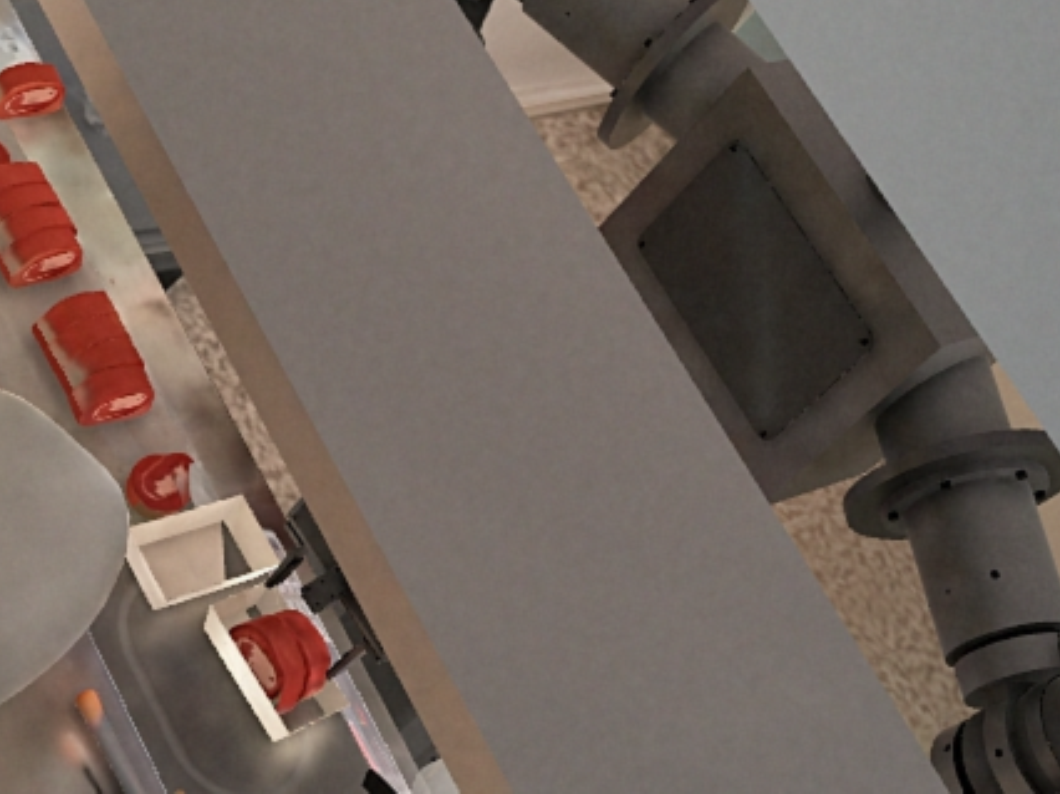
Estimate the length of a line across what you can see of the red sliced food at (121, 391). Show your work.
Actual size ≈ 8.4 cm
Opposite edges: (72, 408), (148, 383)
Apparent size = √((148 − 72)² + (408 − 383)²) = 80 px
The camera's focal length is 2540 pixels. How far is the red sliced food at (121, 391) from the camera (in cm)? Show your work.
Depth = focal length × actual size / apparent size = 2540 × 8.4 / 80 = 266.7 cm
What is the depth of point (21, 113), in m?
2.921
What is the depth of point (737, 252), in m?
2.429
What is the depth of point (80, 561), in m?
2.017
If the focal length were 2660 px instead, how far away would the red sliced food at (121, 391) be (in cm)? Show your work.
Depth = focal length × actual size / apparent size = 2660 × 8.4 / 80 = 279.3 cm
